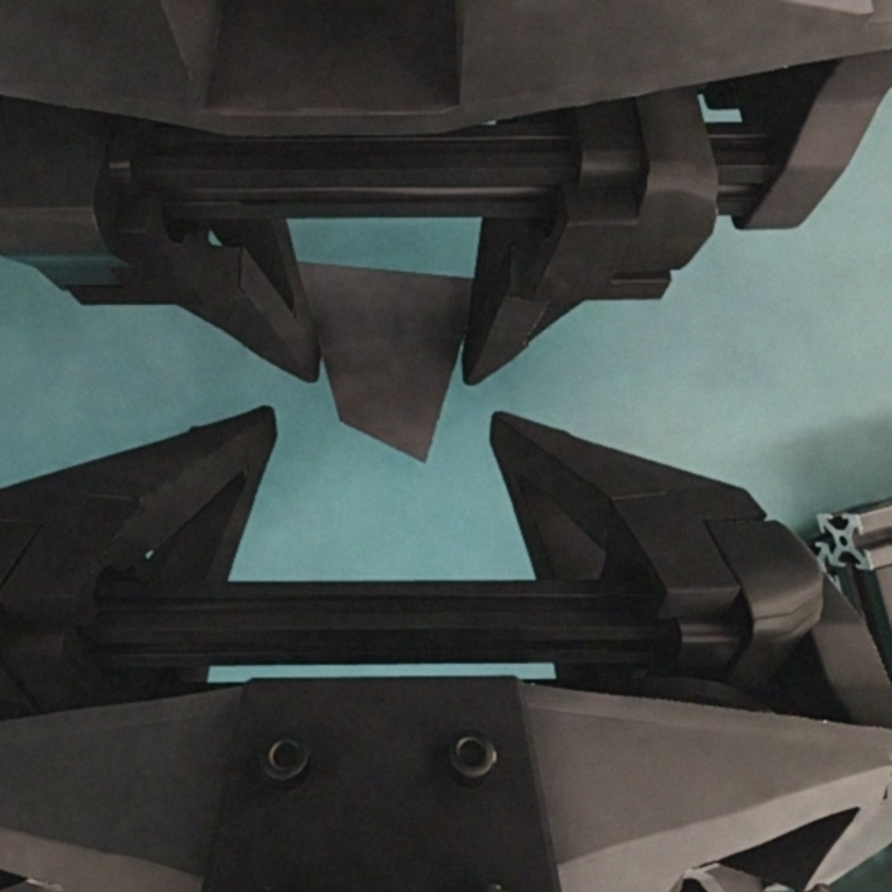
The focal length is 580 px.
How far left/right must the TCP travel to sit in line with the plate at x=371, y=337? 0.4 cm to the left
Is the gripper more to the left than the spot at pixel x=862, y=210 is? Yes
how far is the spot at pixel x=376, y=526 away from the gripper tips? Approx. 8.5 cm
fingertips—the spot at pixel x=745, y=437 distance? Approx. 17.4 cm
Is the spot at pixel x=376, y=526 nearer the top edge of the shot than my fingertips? No
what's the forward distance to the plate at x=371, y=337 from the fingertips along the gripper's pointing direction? Approx. 2.5 cm
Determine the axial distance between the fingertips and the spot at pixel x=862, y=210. Approx. 13.2 cm
